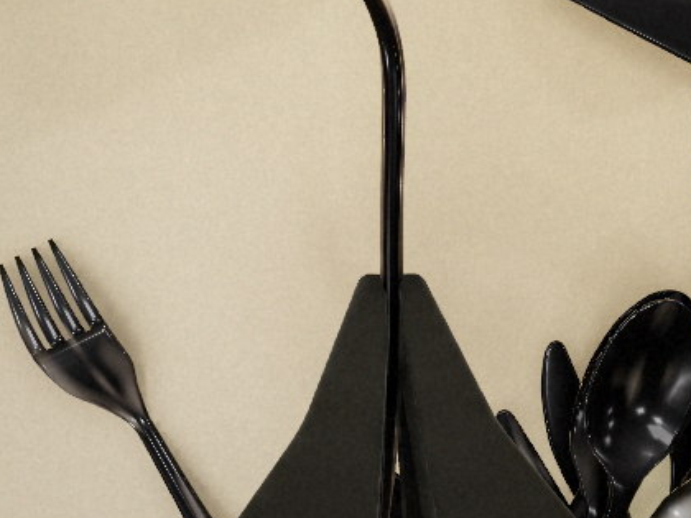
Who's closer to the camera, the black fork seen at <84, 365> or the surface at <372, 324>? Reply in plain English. Should be the surface at <372, 324>.
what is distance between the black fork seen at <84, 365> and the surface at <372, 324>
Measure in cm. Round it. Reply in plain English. Roughly 15 centimetres in a straight line.
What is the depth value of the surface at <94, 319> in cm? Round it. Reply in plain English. Depth: 22 centimetres.
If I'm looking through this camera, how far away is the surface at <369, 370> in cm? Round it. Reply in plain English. 8 centimetres.
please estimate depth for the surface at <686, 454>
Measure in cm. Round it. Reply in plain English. About 23 centimetres from the camera.
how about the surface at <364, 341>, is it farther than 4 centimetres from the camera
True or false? true
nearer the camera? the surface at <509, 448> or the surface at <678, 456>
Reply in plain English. The surface at <509, 448>, I think.
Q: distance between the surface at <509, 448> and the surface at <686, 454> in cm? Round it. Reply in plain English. Roughly 18 centimetres.
